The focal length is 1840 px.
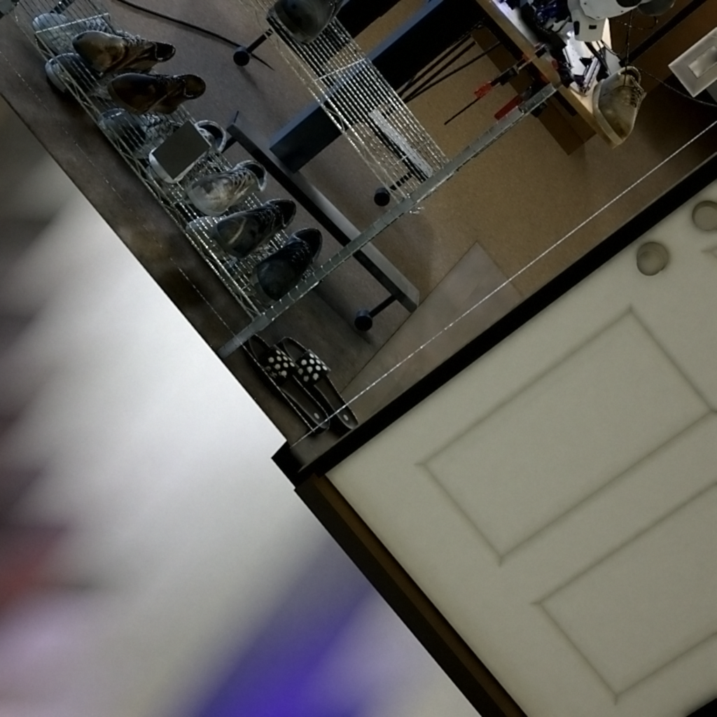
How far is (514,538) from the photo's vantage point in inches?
157.76

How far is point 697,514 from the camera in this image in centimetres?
387.4

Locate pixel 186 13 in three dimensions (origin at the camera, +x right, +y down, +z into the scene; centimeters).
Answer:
(-48.5, -97.4, 520.4)

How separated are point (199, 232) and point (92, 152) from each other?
12.22 inches

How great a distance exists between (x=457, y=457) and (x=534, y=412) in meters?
0.204

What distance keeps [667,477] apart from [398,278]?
1.113m

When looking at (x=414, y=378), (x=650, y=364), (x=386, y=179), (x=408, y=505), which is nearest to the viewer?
(x=650, y=364)

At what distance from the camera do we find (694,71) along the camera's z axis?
11.989ft

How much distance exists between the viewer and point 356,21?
514.4cm

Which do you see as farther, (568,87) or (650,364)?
(568,87)

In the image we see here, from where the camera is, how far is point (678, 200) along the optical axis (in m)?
3.666

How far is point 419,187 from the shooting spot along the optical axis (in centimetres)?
390.2

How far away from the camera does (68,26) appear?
4.403m

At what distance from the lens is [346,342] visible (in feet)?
15.428

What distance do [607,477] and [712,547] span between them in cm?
26.5

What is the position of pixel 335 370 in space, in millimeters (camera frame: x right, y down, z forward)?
(-56, 30, 4549)

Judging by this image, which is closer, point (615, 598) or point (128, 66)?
point (615, 598)

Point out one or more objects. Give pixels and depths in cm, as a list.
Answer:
- dark trainer (237,236): 410.1 cm
- light switch (696,61): 364.7 cm
- dark brown shoe (141,90): 414.3 cm
- wire shoe rack (323,272): 400.9 cm
